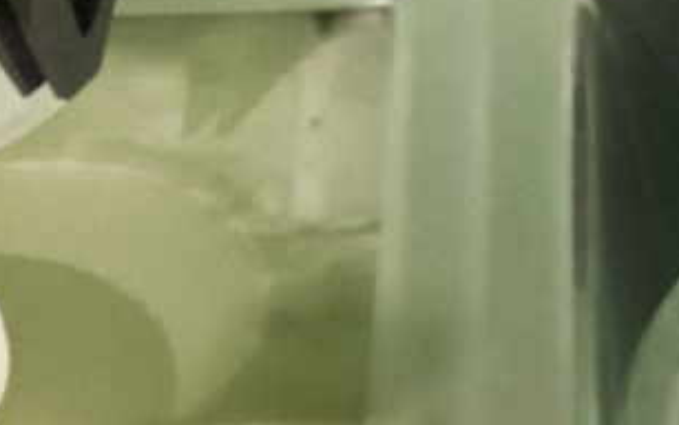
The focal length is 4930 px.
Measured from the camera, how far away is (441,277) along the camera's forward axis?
3.679 feet

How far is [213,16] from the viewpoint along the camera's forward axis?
122.2 centimetres

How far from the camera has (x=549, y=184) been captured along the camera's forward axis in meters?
1.150

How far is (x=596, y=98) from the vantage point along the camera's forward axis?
4.030 ft

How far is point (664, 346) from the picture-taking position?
3.869 feet

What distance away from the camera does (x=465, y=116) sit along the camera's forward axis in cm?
117.6

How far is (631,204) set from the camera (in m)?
1.274

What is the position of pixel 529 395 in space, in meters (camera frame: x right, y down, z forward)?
(0.042, 0.040, 1.082)

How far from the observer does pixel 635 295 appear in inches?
50.59

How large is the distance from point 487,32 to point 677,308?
0.271 ft

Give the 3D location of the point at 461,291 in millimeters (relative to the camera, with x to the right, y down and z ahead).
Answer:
(28, 18, 1116)

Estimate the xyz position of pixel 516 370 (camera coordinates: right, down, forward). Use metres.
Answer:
(0.039, 0.035, 1.090)

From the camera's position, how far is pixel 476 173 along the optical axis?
115.5 cm
